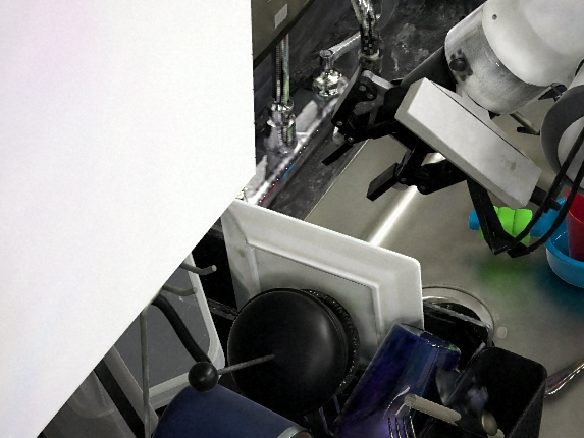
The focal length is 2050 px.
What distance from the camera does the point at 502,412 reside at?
5.608ft

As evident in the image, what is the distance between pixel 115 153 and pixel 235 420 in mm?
413

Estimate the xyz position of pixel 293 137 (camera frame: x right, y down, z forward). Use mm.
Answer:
(1, -82, 2059)

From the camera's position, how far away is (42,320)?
1162 mm

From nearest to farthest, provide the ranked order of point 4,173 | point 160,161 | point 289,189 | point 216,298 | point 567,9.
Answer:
point 4,173
point 160,161
point 567,9
point 216,298
point 289,189

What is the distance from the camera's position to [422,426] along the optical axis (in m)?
1.64

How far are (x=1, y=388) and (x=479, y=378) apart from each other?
61.6 centimetres

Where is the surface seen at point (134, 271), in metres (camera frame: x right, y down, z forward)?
(-0.096, 0.032, 1.251)

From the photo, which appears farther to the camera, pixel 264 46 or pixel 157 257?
pixel 264 46

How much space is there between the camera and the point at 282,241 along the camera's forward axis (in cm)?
167.2

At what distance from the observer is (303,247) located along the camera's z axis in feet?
5.46

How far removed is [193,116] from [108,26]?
14.7cm

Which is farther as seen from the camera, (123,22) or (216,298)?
(216,298)

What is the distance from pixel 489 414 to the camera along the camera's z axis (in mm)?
1656

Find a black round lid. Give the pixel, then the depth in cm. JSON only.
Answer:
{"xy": [307, 347], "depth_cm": 162.2}

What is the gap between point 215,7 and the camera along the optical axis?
48.66 inches

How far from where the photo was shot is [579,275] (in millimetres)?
2136

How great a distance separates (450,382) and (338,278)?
124 millimetres
